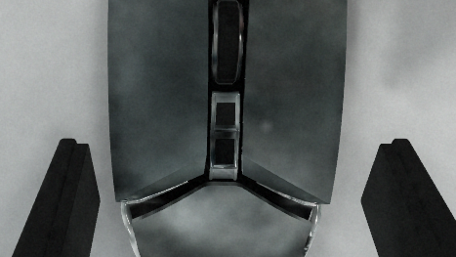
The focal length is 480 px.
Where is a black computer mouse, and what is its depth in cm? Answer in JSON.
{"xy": [236, 113], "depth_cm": 12.1}
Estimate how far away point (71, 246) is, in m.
0.103
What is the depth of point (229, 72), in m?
0.117
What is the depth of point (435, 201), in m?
0.104
